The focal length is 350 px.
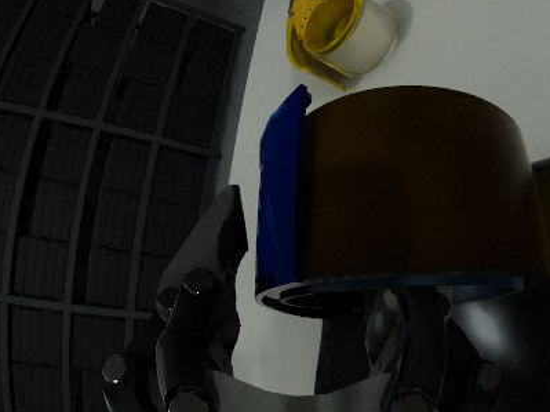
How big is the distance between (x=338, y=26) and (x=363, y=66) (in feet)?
0.230

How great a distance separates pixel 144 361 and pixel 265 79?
0.497 metres

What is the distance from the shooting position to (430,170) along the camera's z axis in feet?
0.226

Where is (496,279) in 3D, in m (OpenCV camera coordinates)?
(0.053, 0.017, 0.070)

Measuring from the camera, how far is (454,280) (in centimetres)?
6.8

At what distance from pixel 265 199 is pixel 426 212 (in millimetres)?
47

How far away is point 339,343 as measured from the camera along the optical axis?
201 mm

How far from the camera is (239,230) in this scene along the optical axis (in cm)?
11.3

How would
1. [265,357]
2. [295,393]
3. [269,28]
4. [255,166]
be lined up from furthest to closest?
[269,28]
[255,166]
[265,357]
[295,393]

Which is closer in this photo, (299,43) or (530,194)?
(530,194)

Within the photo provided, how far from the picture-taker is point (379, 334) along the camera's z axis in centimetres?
9.3

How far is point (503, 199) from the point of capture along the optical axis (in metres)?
0.067

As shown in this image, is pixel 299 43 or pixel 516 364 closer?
pixel 516 364

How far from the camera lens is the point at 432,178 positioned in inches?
2.69

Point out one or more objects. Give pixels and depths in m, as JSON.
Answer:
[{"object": "yellow tape dispenser", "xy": [341, 13], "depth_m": 0.324}, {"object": "brown tape roll", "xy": [429, 159], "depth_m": 0.070}, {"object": "clear tape roll", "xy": [371, 25], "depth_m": 0.272}, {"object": "blue tape dispenser", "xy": [272, 203], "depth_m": 0.093}]

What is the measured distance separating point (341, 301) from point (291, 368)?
8.67 inches

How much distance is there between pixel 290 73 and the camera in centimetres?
45.1

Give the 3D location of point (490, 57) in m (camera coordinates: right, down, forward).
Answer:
(0.149, -0.110, 0.200)
